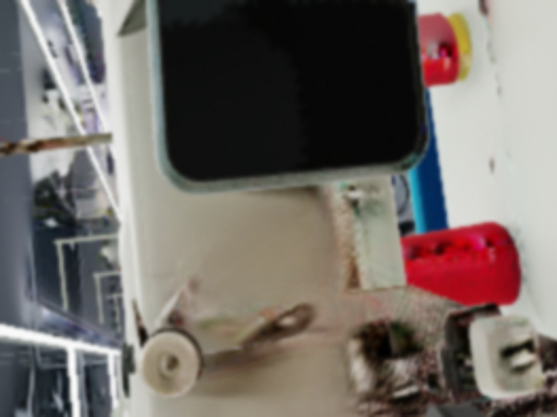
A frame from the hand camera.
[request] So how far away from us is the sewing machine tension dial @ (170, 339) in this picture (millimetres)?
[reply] 216 mm
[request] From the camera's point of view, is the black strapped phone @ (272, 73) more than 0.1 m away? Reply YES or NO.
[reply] YES
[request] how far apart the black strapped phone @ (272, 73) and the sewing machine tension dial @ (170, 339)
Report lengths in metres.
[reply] 0.073 m
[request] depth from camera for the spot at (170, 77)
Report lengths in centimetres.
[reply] 21.7 cm
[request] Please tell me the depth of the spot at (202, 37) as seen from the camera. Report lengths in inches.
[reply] 8.7 in
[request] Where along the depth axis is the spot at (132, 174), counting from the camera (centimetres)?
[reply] 24.1 cm
